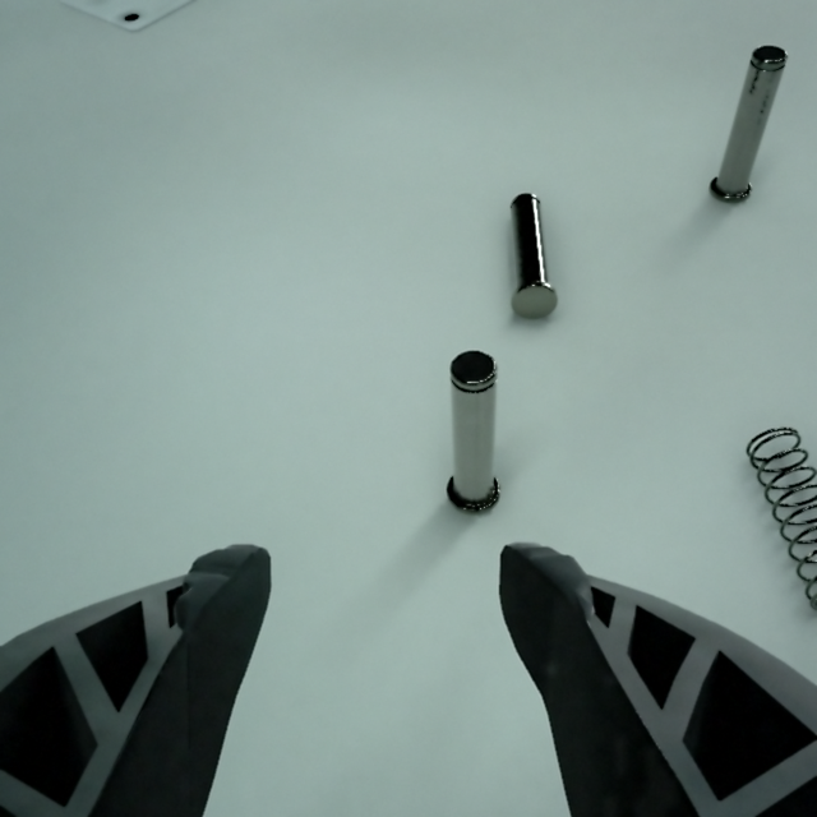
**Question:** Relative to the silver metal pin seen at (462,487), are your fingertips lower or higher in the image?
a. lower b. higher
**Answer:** a

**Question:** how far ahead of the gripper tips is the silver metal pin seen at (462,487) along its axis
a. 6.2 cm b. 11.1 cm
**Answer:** b

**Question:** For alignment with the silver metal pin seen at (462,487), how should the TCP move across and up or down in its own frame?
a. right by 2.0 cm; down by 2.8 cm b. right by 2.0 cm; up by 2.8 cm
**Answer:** a

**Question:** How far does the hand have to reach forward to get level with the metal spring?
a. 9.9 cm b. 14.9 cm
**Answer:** a

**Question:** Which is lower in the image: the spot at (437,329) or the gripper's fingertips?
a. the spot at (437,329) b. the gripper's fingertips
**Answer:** b

